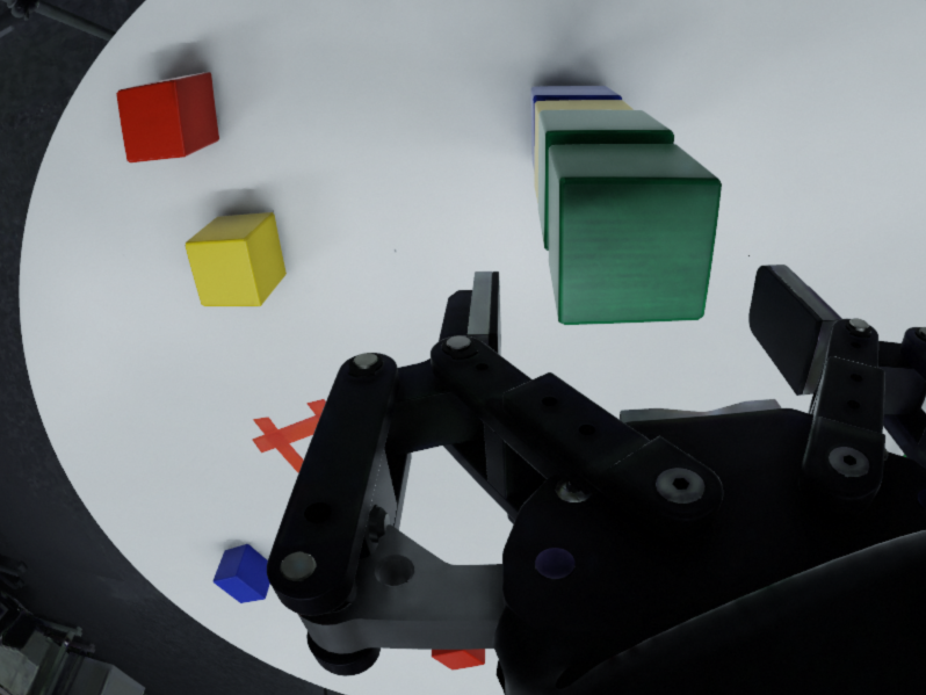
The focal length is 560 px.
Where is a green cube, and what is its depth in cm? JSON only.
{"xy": [628, 225], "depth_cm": 16.3}
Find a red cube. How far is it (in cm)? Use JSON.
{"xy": [149, 120], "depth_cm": 28.3}
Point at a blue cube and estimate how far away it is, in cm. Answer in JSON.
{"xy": [236, 570], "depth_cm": 49.2}
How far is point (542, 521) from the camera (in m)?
0.073
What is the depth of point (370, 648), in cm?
6.9
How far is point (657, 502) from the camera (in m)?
0.066
